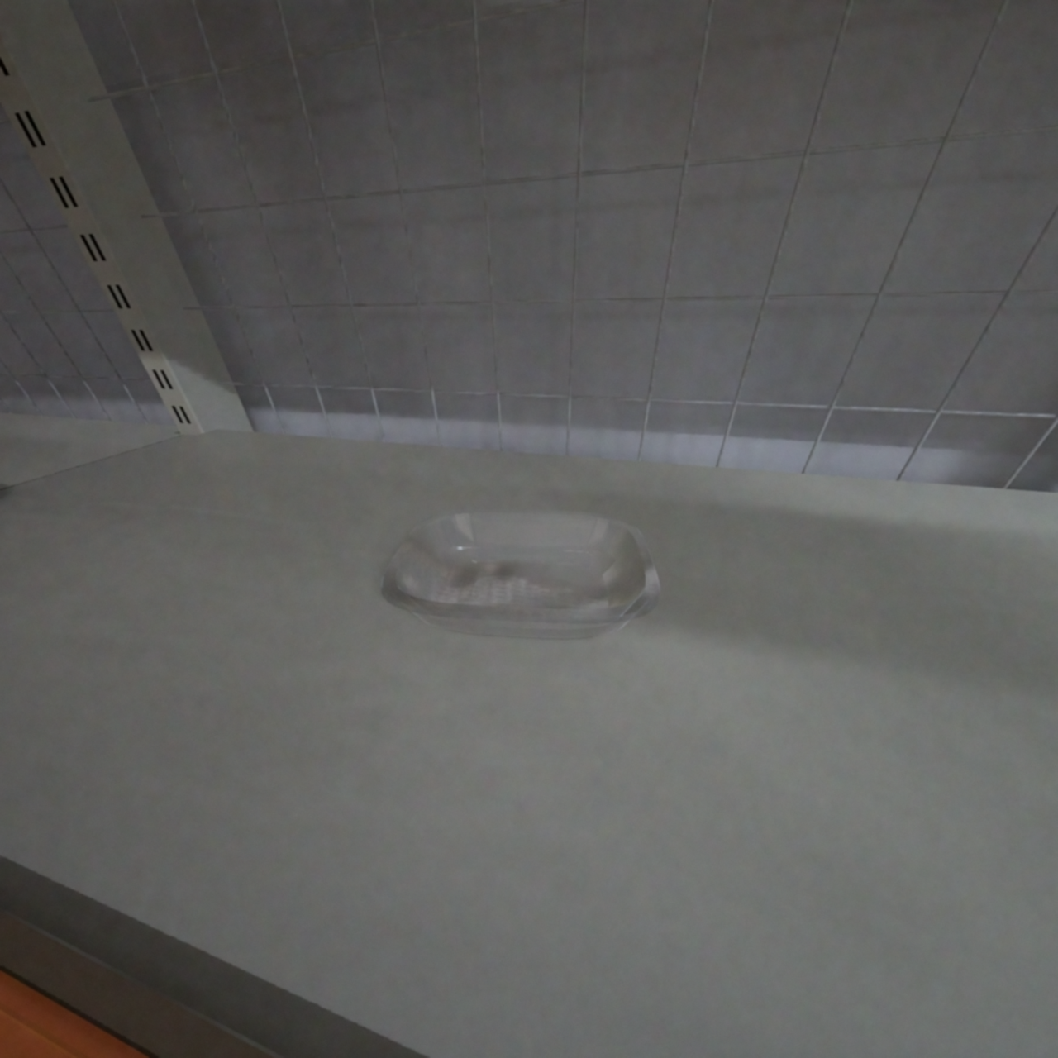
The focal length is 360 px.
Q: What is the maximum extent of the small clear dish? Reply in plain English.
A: That's around 10.1 centimeters.
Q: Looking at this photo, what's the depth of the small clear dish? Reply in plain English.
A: It's roughly 15.9 centimeters from the lens.
